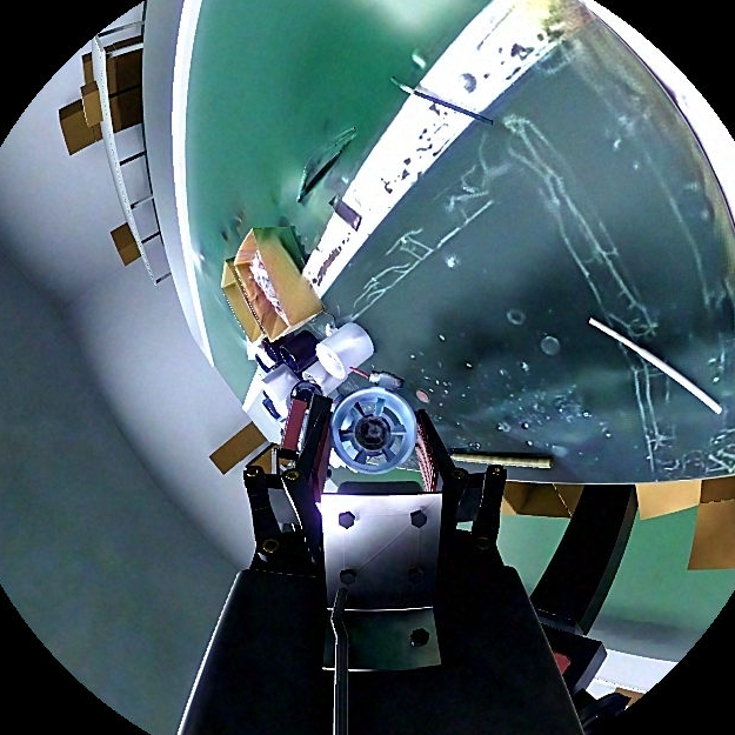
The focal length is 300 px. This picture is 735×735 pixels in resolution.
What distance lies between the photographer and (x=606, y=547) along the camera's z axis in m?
0.44

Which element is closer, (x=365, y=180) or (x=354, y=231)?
(x=365, y=180)

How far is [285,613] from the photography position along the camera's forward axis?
0.191ft

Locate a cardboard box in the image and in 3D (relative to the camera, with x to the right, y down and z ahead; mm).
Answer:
(303,299), at (-91, -98, 410)

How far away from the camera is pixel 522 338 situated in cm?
22.5

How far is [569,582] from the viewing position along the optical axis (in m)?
0.43

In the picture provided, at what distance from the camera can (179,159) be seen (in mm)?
495

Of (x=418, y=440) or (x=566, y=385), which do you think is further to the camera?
(x=566, y=385)

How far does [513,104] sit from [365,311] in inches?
11.05

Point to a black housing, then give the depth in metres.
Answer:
(306, 352), 0.498 metres

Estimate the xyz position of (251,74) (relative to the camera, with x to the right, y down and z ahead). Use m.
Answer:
(-0.156, -0.390, 0.232)

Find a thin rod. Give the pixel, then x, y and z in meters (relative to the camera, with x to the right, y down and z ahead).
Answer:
(650, 358), at (0.198, -0.006, 0.139)

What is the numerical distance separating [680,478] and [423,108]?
387 millimetres

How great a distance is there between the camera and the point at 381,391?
192mm

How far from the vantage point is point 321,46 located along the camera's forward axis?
16.4 centimetres

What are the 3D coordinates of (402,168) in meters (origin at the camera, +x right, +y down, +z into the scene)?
(0.029, -0.163, 0.204)

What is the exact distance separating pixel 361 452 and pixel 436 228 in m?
0.19

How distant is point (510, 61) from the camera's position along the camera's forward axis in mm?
93

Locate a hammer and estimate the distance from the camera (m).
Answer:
[540,460], 0.276 m

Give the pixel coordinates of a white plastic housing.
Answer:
[345,353]

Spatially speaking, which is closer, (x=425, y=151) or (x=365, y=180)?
(x=425, y=151)

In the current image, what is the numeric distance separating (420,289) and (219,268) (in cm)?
71.3

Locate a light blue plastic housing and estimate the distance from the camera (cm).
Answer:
[369,433], 20.1 cm
